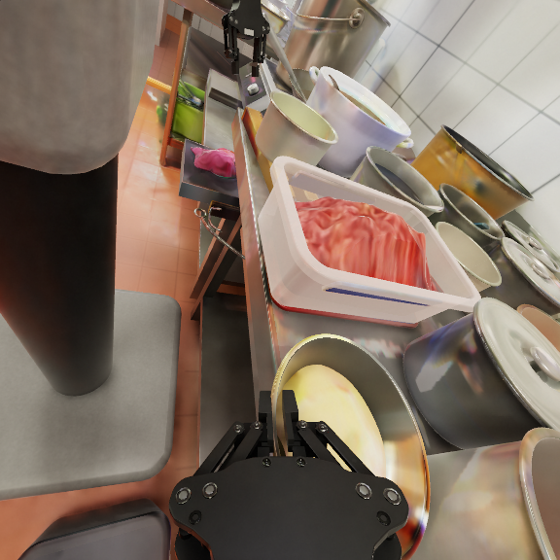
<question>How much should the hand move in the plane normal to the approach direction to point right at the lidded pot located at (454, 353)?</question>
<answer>right 17.6 centimeters, down 1.3 centimeters</answer>
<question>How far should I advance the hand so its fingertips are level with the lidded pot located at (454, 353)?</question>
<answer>8.1 centimeters</answer>
